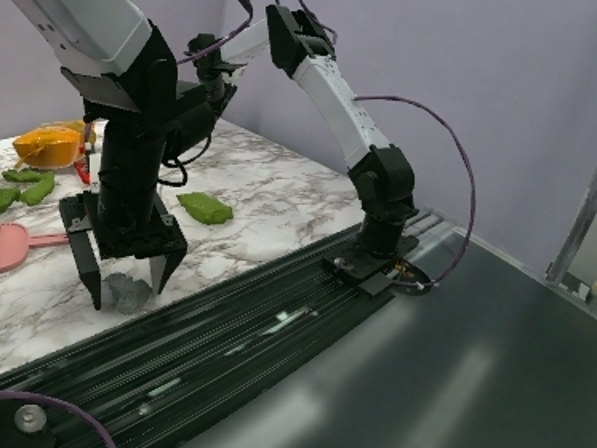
Camera distance of point (108, 39)?
Options: 9.6 inches | 18.0 inches | 2.7 inches | 5.1 inches
Answer:
9.6 inches
Looking at this photo, is the orange snack bag near (32, 149) or point (429, 400) farther from where the picture was taken?
Options: point (429, 400) | the orange snack bag near (32, 149)
Answer:
the orange snack bag near (32, 149)
the camera and point (64, 423) more than 28 inches apart?
Options: No | Yes
Answer:
No
